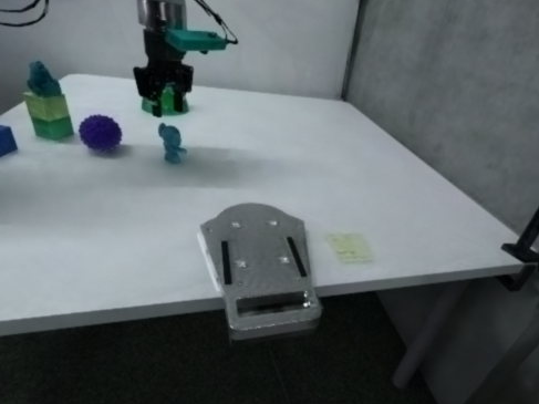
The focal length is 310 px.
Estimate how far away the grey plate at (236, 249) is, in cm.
48.6
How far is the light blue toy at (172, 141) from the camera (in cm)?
73.1
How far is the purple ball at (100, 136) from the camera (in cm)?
70.6
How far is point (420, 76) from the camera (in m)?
1.070
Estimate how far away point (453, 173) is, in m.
0.925
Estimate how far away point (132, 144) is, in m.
0.796
